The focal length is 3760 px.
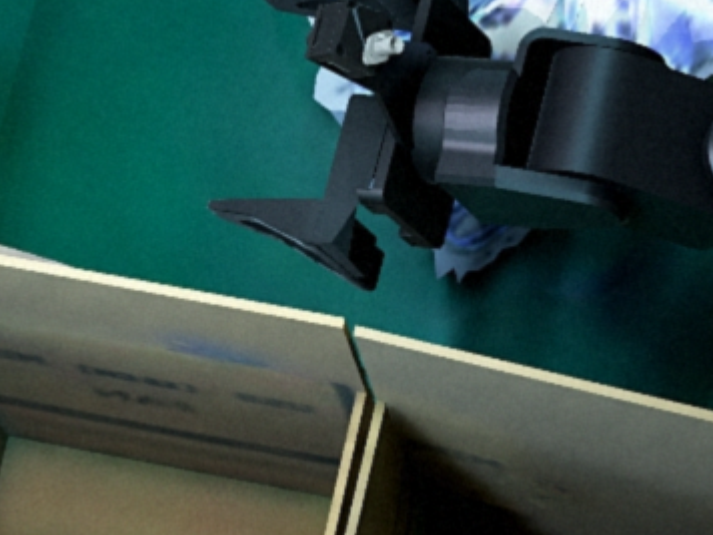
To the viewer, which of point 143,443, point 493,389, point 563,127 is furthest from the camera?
point 143,443

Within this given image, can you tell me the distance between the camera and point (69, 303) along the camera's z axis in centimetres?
153.6

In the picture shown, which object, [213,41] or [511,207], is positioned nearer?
[511,207]

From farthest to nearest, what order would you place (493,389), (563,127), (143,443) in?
(143,443)
(563,127)
(493,389)

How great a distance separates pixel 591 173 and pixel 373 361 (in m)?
0.146

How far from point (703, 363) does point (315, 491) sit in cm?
19.7

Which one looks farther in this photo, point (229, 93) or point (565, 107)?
point (229, 93)

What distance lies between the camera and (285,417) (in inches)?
65.22

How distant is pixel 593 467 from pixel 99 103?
40.6cm

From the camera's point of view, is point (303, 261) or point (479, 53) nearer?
point (479, 53)

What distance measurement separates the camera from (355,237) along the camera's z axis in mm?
1655

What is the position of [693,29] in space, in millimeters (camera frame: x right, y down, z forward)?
(158, -112, 1766)

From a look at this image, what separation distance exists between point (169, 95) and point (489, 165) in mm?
307

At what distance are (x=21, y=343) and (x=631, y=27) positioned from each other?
0.347m

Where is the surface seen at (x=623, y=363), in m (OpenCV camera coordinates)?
(0.129, 0.046, 1.817)

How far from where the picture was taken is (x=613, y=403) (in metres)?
1.468

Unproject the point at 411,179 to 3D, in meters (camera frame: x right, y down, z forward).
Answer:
(0.024, -0.039, 1.649)

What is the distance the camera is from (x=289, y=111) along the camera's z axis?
6.131 ft

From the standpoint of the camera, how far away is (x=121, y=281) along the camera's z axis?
4.888ft

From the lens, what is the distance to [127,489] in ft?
5.963

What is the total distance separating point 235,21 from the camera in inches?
74.19

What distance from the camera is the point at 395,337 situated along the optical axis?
1473 mm

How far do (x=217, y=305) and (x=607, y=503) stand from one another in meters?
0.250
